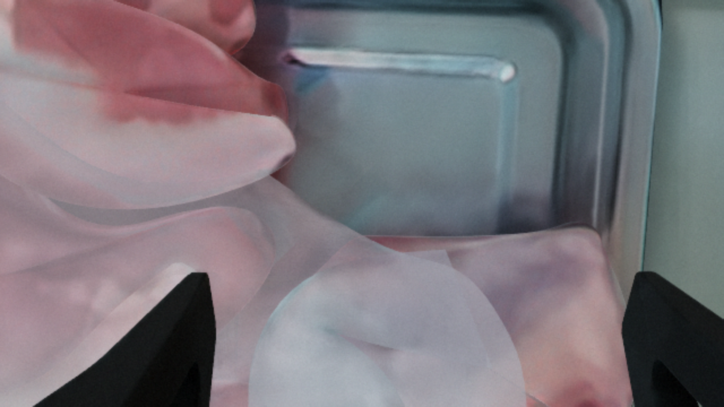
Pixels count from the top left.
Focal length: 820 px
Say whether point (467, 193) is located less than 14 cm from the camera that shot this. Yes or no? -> no
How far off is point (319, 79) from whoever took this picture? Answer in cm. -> It's about 32.3 cm away.
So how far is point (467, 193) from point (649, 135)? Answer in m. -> Best guess: 0.074 m.
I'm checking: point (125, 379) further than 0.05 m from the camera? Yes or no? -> yes
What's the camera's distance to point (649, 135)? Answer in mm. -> The depth is 293 mm.
